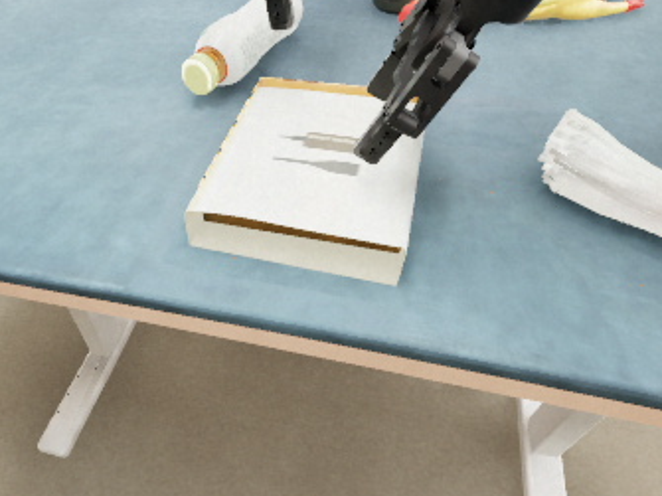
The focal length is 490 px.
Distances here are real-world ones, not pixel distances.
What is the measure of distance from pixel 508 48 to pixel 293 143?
15.29 inches

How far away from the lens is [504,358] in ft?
1.175

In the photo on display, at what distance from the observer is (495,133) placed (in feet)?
1.848

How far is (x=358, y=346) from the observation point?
364 mm

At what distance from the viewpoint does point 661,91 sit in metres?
0.642

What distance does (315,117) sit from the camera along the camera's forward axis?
483 millimetres

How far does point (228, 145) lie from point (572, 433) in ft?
2.846

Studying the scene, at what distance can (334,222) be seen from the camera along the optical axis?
14.99 inches

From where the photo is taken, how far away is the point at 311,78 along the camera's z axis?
2.071 feet

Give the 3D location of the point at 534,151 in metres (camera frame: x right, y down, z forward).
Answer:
(0.184, -0.088, 0.544)

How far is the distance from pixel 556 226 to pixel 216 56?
38.5cm

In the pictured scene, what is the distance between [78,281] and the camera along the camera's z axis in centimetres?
36.7

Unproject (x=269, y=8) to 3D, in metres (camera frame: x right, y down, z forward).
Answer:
(-0.065, -0.206, 0.453)

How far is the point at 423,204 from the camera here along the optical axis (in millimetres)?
471

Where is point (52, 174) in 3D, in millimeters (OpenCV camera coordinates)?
(-291, -74, 461)
